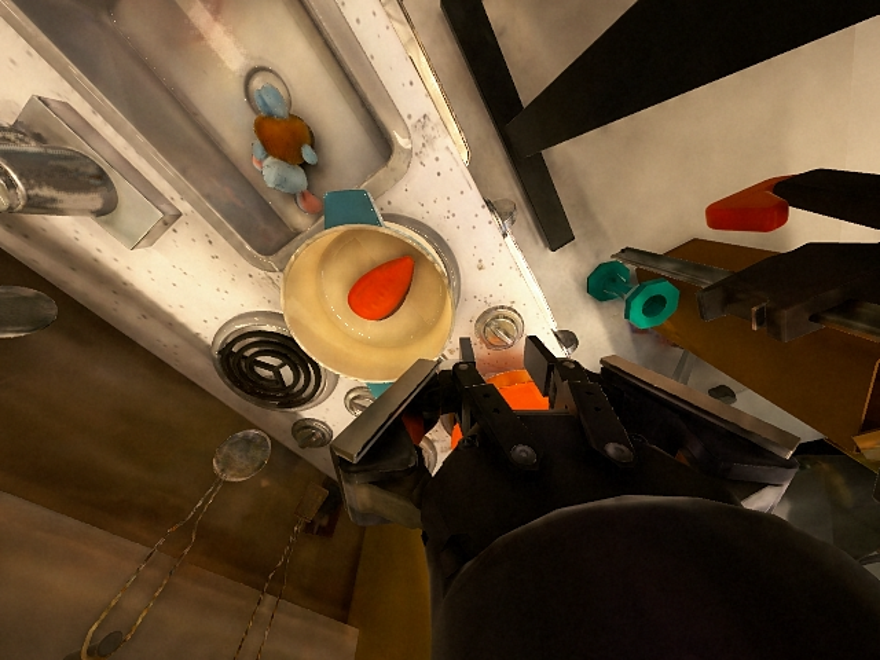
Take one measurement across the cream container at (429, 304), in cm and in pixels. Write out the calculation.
True size ≈ 12.6 cm
Edges: (312, 357), (417, 234)
Size in the image = √((417 - 312)² + (357 - 234)²) = 162 px
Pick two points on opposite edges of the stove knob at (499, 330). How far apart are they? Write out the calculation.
True size ≈ 3.5 cm
Edges: (482, 330), (516, 330)
Size in the image = 516 - 482 = 34 px
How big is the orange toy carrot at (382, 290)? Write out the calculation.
True size ≈ 6.3 cm
Edges: (354, 312), (413, 268)
Size in the image = √((413 - 354)² + (312 - 268)²) = 74 px
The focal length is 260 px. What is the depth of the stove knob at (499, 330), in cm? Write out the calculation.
Depth = focal length × true size / size in the image = 260 × 3.5 / 34 = 26.8 cm
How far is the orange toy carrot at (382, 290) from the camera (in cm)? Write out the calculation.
Depth = focal length × true size / size in the image = 260 × 6.3 / 74 = 22.1 cm
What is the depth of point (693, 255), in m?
0.740
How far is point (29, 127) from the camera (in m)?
0.180
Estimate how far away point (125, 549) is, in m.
0.195
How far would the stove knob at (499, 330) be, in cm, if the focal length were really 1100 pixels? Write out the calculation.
Depth = focal length × true size / size in the image = 1100 × 3.5 / 34 = 113.2 cm
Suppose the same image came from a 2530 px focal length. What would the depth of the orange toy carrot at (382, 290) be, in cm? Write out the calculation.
Depth = focal length × true size / size in the image = 2530 × 6.3 / 74 = 215.4 cm
